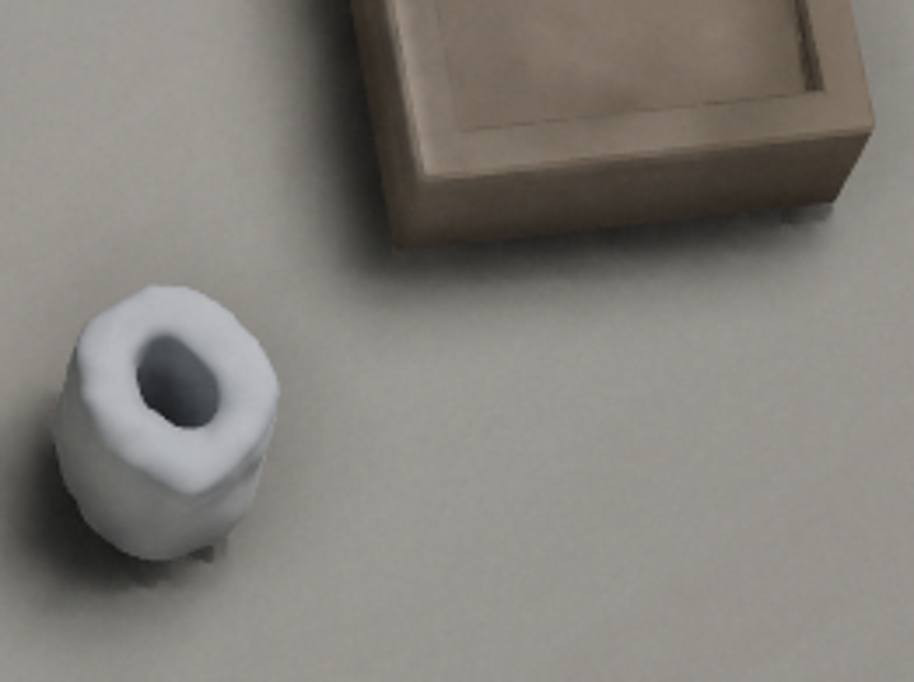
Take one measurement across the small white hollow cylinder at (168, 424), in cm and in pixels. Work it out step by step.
Physical span ≈ 2.1 cm
Edge pixels: (60, 392), (266, 453)
Span in pixels = √((266 − 60)² + (453 − 392)²) = 215 px
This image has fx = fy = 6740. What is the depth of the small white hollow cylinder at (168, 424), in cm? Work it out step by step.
Distance = focal length × physical span / span in pixels = 6740 × 2.1 / 215 = 65.8 cm
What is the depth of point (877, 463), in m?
0.67
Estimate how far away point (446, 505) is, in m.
0.66
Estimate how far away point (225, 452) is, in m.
0.63
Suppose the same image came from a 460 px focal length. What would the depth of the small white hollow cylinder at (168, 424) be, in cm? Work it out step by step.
Distance = focal length × physical span / span in pixels = 460 × 2.1 / 215 = 4.5 cm
